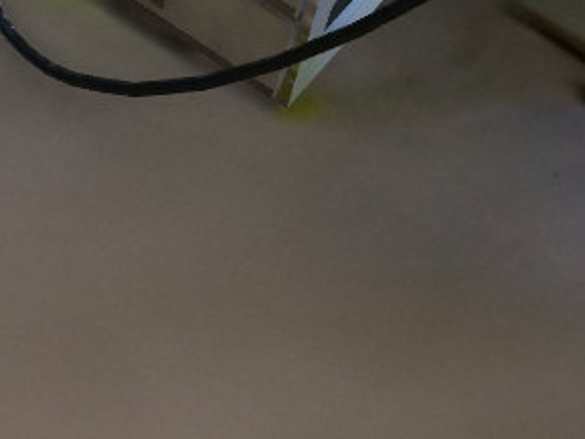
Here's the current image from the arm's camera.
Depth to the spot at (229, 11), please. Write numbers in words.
three hundred ninety-six millimetres
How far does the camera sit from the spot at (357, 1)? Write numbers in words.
four hundred forty-three millimetres
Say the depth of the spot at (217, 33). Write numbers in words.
four hundred twelve millimetres
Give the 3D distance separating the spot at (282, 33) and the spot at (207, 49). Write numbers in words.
forty-eight millimetres
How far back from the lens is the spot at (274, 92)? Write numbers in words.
four hundred eighteen millimetres
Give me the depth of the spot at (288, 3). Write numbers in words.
three hundred seventy-three millimetres
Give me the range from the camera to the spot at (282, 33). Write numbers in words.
three hundred eighty-eight millimetres
